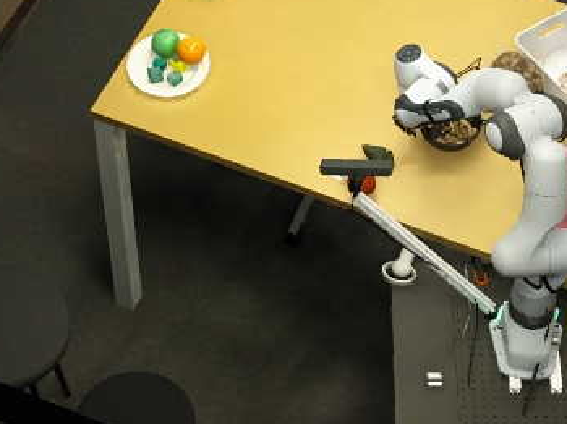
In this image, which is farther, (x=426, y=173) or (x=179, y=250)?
(x=179, y=250)

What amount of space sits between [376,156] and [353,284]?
1.046 metres

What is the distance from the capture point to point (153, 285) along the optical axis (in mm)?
5806

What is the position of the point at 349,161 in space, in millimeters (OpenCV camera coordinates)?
(155, -121, 4280)

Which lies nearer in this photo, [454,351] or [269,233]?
[454,351]

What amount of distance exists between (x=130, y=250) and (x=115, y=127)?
0.617 metres

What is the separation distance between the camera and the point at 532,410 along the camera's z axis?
4521mm

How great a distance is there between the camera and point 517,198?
4.793 metres

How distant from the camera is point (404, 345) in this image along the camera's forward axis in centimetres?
464.3

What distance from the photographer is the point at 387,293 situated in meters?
5.796

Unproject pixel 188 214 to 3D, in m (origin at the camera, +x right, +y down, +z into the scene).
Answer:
(-0.313, 0.008, 5.972)

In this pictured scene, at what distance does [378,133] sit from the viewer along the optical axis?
16.125 ft

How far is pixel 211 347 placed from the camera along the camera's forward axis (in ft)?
18.612

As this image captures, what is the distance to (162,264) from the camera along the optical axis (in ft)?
19.206

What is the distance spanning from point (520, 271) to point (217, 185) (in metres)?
1.904

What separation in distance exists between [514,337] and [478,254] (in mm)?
284

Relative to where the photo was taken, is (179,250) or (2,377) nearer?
(2,377)

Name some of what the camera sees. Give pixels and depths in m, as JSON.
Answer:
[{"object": "green fruit", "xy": [167, 38], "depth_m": 5.000}, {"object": "white plate", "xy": [138, 73], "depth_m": 5.015}]
